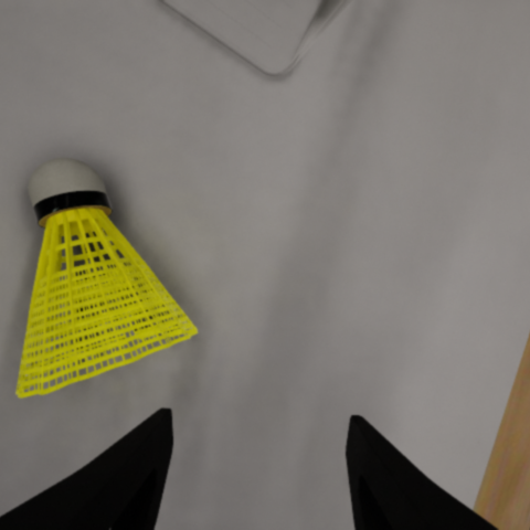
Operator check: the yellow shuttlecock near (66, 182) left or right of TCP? Left
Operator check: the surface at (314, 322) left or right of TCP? Right
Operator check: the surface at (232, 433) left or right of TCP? Left
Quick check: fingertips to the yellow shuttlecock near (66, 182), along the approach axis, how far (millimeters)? 46 millimeters
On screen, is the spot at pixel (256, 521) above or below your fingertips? Below
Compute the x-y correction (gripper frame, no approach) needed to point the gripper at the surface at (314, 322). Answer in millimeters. 24 millimeters right, 12 millimeters down
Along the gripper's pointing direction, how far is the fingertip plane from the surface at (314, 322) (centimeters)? 8.6 centimeters
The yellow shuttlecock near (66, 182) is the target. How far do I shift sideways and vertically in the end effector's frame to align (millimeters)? 68 millimeters left, 64 millimeters up
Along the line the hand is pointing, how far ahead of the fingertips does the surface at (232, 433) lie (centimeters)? 6.2 centimeters
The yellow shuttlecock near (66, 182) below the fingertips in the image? No
